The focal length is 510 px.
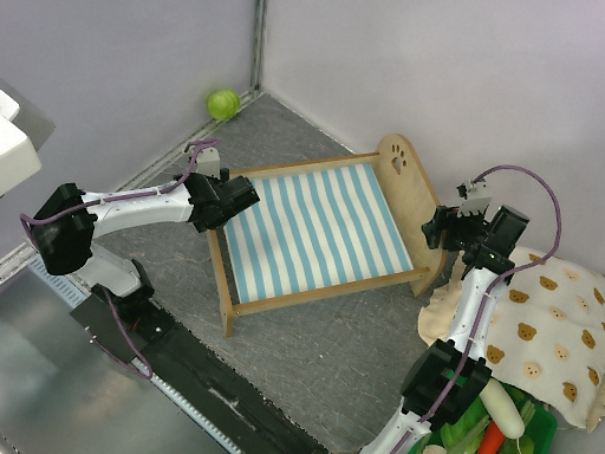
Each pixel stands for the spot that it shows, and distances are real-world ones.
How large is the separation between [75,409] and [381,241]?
30.14 inches

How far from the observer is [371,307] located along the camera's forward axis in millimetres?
1257

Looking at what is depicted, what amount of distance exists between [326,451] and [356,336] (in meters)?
0.27

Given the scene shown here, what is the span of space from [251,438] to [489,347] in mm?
545

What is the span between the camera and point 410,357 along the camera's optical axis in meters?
1.20

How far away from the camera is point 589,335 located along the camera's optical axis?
1.10 metres

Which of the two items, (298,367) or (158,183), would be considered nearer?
(298,367)

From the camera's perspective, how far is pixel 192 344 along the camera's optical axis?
114.3 cm

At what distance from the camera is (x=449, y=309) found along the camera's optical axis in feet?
3.92

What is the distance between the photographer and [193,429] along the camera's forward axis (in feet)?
3.44

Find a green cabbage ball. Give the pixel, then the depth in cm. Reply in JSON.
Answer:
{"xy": [220, 106], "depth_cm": 144.4}

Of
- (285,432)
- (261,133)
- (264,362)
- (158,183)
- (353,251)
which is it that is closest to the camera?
(285,432)

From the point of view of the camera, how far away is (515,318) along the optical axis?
1.11 meters

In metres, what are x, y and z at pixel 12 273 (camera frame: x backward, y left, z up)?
(-1.167, 0.665, -0.107)

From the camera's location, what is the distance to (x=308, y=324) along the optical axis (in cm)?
121.0

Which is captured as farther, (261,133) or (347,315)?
(261,133)

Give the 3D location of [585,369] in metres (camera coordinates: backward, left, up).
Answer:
(-1.066, -0.593, -0.298)

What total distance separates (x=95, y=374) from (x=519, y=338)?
0.91 m

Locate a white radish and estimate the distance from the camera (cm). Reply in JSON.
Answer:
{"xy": [503, 407], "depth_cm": 107.5}
